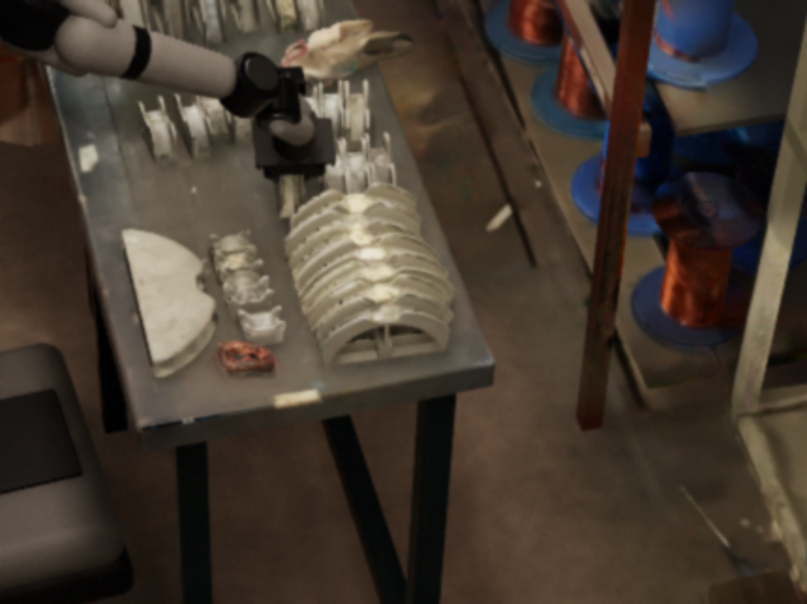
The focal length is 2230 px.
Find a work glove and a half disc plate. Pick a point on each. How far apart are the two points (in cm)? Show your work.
Work glove: at (329, 49), depth ≈ 314.1 cm
Half disc plate: at (169, 347), depth ≈ 270.4 cm
Difference across the image ≈ 45.0 cm
Depth difference = 314.1 - 270.4 = 43.7 cm
Total distance = √(difference across the image² + depth difference²) = √(45.0² + 43.7²) = 62.7 cm
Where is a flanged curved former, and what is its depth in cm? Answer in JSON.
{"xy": [353, 269], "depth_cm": 276.5}
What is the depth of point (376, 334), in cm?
275.3
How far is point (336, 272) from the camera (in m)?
2.761
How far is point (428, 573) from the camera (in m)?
3.108
